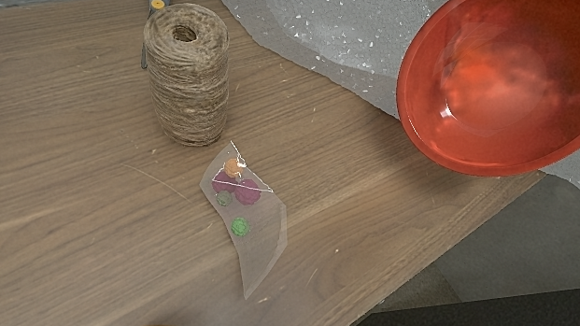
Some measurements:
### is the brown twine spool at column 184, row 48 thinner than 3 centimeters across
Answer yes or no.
No.

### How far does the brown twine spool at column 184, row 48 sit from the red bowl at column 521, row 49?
30.6 centimeters.

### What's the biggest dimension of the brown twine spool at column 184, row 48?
11.9 centimeters.

